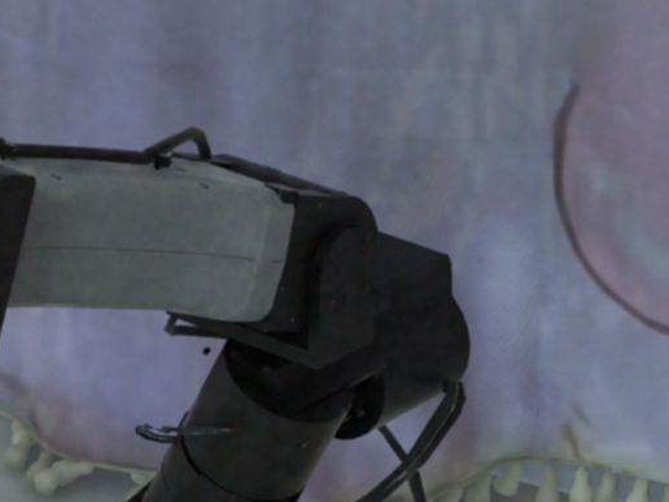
Operator: From where this photo was taken, how far away is point (x=557, y=433)?
a) 2.25 m
b) 7.86 m
c) 4.21 m
Robot: a
Operator: From where this photo was taken, how far away is point (x=639, y=285)?
a) 1.05 m
b) 2.18 m
Robot: b
Operator: From where this photo was taken, how far away is point (x=122, y=341)?
a) 2.27 m
b) 4.67 m
c) 1.11 m
Robot: a
Operator: From where this photo was taken, how far away is point (x=203, y=58)?
a) 2.18 m
b) 0.29 m
c) 1.12 m
d) 0.57 m
Robot: a
Operator: From where this photo was taken, how far away is point (x=261, y=212)?
a) 5.48 m
b) 1.89 m
c) 3.22 m
d) 9.32 m
Robot: b
